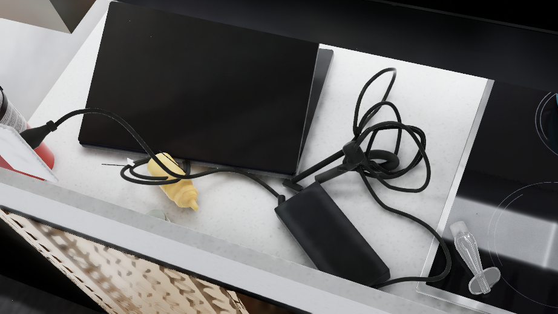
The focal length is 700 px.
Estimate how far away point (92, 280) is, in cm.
132.2
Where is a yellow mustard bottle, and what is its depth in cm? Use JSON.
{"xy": [187, 193], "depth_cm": 98.3}
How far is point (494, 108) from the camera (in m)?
1.01
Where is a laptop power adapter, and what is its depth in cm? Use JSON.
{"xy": [315, 230], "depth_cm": 92.7}
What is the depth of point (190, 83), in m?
1.06
